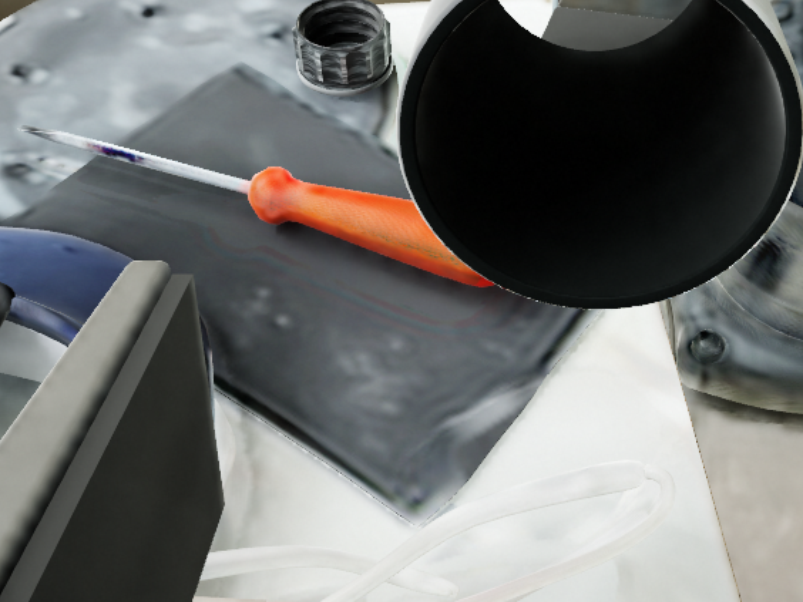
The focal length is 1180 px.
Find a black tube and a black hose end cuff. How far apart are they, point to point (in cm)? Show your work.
Black tube: pixel (602, 182), depth ≈ 18.4 cm
Black hose end cuff: pixel (349, 76), depth ≈ 54.6 cm
Difference in the image plane ≈ 10.6 cm
Depth difference = 54.6 − 18.4 = 36.2 cm
Distance = √(difference in the image plane² + depth difference²) = √(10.6² + 36.2²) = 37.7 cm
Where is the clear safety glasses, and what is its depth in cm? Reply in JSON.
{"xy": [654, 486], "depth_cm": 38.5}
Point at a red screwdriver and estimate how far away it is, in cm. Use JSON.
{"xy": [399, 225], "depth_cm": 46.1}
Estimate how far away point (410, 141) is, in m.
0.15
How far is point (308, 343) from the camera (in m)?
0.46
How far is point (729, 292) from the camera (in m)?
1.35
